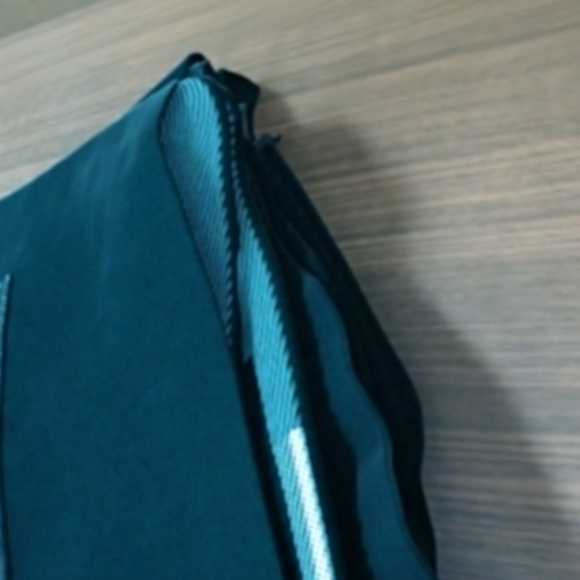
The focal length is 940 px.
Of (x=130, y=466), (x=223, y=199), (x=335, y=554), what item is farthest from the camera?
(x=223, y=199)

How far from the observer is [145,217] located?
280 millimetres

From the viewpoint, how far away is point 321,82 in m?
0.37

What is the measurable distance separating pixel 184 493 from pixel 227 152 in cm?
10.6

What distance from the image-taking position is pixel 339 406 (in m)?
0.24

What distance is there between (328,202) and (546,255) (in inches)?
3.52

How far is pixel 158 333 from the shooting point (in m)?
0.27

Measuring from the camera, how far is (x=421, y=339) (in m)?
0.28

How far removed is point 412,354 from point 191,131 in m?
0.10

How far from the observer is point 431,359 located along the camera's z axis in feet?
0.92

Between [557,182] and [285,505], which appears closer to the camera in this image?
[285,505]

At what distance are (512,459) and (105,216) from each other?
0.14m

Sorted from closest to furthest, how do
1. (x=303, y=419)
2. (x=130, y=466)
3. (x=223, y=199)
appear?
1. (x=303, y=419)
2. (x=130, y=466)
3. (x=223, y=199)

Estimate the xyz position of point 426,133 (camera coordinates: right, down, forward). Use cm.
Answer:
(4.7, -5.4, 32.5)

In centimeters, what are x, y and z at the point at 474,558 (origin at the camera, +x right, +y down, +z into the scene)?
(4.7, 6.9, 24.2)

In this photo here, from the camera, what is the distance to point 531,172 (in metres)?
0.29

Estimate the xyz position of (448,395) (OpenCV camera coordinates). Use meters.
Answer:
(0.045, 0.030, 0.270)

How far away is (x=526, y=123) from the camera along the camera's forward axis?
0.30 m

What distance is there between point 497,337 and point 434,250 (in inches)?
1.61

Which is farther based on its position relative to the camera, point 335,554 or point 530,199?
point 530,199

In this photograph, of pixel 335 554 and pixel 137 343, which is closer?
pixel 335 554

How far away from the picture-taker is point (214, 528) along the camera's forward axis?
233 mm

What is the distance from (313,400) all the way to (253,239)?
0.185ft
